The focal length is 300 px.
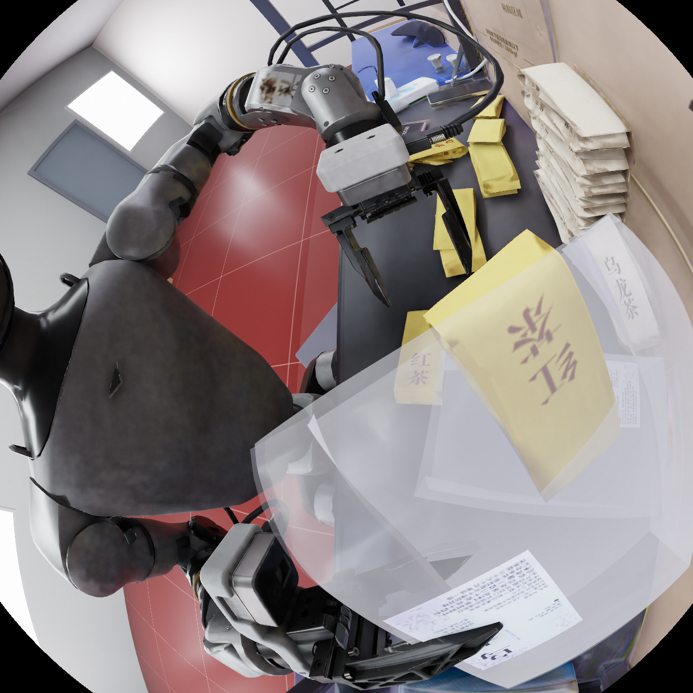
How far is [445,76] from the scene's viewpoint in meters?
0.537

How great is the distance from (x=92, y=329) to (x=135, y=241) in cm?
8.7

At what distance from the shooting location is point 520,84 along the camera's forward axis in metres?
0.311

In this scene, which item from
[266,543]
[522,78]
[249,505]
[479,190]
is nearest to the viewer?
[266,543]

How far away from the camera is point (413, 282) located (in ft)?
1.310

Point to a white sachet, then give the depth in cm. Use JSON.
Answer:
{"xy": [566, 88], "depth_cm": 15.3}

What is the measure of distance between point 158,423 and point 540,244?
0.246 metres

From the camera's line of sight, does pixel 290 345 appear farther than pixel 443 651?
Yes

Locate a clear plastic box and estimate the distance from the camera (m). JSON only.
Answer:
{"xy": [432, 456], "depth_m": 0.076}

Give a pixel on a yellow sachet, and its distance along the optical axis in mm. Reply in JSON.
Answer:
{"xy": [485, 155], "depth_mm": 368}

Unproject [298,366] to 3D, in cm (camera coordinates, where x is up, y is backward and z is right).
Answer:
(-10.0, -146.7, -23.8)

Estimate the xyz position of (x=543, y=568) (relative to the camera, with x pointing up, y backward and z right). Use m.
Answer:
(-0.080, -0.070, 0.070)

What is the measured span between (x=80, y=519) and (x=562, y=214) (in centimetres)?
54.4

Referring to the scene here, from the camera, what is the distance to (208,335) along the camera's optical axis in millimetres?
246

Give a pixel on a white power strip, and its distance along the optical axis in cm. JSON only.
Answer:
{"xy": [420, 85], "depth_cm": 50.7}

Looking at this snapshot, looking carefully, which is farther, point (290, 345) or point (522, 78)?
point (290, 345)

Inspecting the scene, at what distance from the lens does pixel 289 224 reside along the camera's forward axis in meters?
1.921

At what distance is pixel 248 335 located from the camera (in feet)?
5.726

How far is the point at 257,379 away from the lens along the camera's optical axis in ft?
1.025

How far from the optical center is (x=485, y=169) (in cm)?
36.1

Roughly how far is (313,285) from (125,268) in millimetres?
1430
